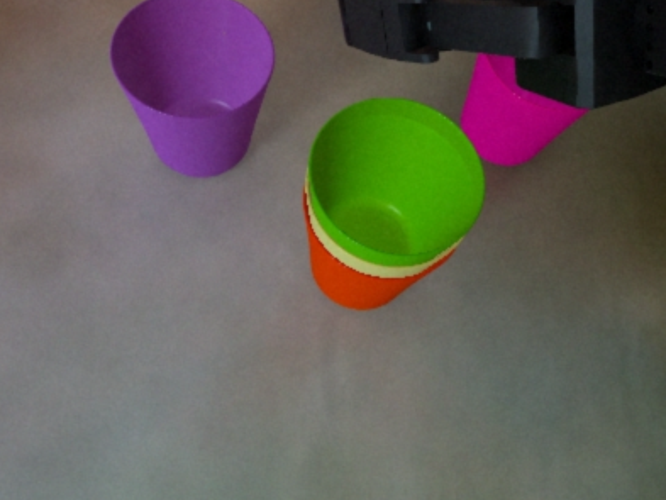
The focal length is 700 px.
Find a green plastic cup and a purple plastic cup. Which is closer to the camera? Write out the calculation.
Green plastic cup: pixel (387, 153), depth ~ 35.5 cm
Purple plastic cup: pixel (185, 114), depth ~ 42.4 cm
Compare the depths: 35.5 < 42.4
Closer: green plastic cup
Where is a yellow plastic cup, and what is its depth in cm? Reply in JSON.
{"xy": [338, 251], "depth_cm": 30.4}
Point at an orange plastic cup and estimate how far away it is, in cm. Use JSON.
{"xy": [346, 285], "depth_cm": 34.2}
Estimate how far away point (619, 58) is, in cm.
23.2
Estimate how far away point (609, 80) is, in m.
0.234
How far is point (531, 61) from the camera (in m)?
0.253
